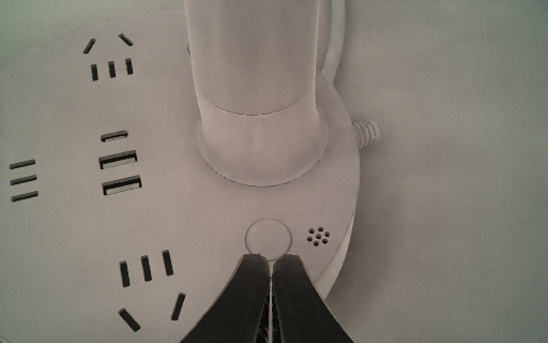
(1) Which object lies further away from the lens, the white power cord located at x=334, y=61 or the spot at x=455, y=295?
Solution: the white power cord located at x=334, y=61
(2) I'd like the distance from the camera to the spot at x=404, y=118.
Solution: 23.5 centimetres
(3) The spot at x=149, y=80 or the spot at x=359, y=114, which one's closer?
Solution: the spot at x=149, y=80
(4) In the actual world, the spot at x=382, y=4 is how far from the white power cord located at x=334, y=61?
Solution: 5.1 centimetres
